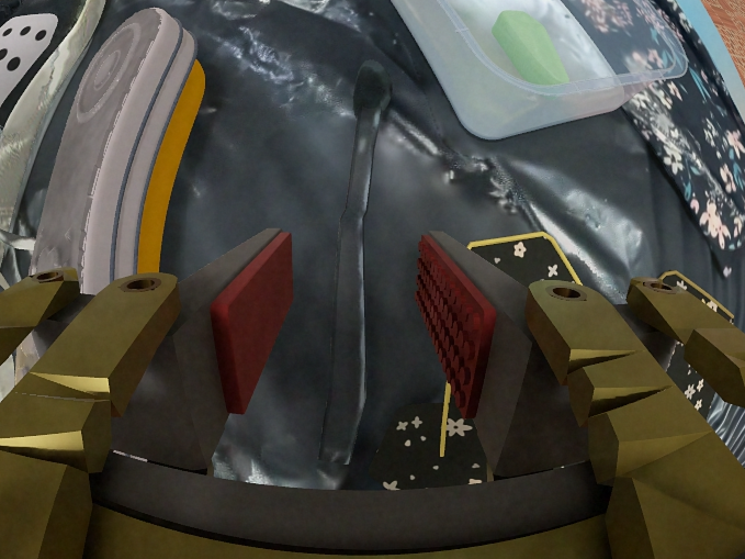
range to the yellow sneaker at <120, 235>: 0.115 m
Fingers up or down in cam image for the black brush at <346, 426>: down
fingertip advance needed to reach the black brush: 0.009 m
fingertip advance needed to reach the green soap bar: 0.075 m
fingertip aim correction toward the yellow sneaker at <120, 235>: 0.088 m to the left and 0.008 m up
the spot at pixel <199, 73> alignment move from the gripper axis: 0.076 m to the left and 0.078 m up
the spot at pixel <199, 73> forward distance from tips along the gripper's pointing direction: 0.064 m
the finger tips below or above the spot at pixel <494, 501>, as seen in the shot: above
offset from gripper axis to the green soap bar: 0.083 m to the right and 0.104 m up
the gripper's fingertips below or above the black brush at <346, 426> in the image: above
